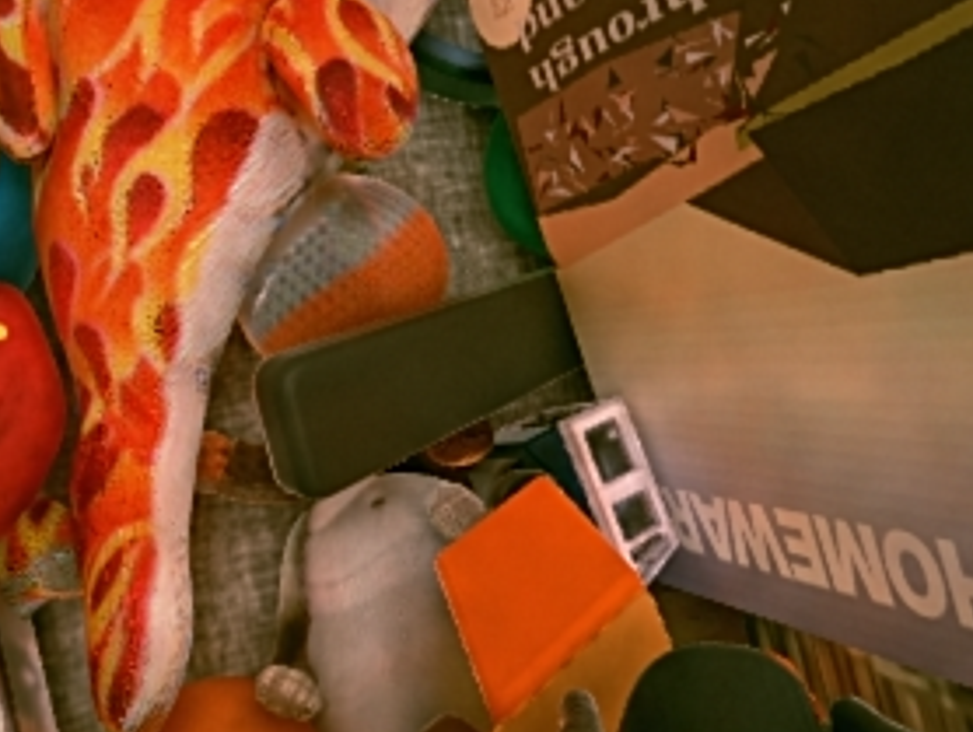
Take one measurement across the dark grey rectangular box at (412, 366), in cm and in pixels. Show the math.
Actual size ≈ 4.5 cm
Edge pixels: (395, 315), (437, 441)
Size in the image = sqrt((437 - 395)^2 + (441 - 315)^2) = 133 px
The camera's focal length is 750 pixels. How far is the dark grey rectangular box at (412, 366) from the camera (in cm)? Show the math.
Distance = focal length * actual size / size in the image = 750 * 4.5 / 133 = 25.4 cm
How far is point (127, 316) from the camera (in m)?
0.222
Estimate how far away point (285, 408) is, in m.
0.208
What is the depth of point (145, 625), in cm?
20.3
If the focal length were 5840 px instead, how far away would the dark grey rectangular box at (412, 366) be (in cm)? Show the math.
Distance = focal length * actual size / size in the image = 5840 * 4.5 / 133 = 197.6 cm
